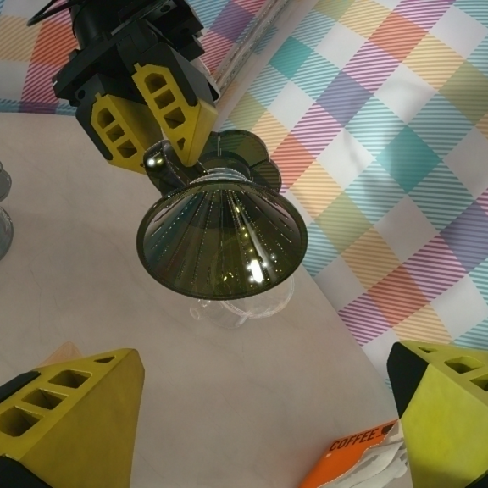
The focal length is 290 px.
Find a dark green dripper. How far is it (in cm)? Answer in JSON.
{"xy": [224, 246], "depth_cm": 22.2}
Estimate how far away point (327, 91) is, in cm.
51.1
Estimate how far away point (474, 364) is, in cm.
6.2
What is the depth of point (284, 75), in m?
0.566
